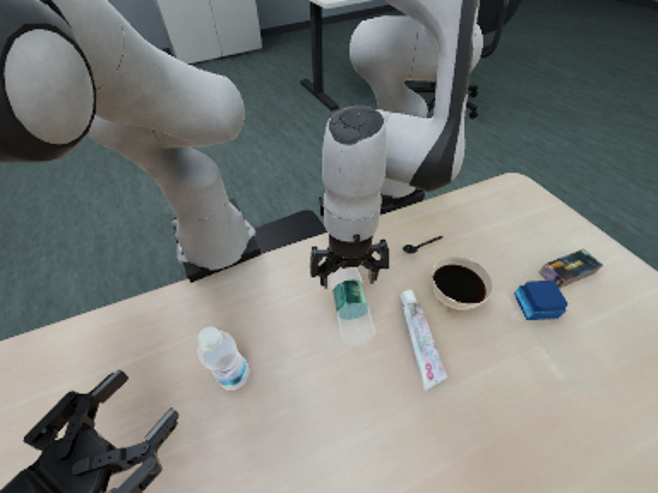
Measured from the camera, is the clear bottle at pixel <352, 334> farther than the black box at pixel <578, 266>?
No
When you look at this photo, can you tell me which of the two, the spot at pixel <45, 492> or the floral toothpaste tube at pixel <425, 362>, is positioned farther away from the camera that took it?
floral toothpaste tube at pixel <425, 362>
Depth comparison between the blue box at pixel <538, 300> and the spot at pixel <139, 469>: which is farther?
blue box at pixel <538, 300>
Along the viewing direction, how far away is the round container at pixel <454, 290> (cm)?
66.4
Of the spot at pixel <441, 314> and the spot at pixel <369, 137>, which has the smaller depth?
spot at pixel <369, 137>
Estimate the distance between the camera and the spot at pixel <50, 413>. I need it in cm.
35.6
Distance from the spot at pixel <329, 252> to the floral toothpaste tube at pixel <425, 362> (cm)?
26.6
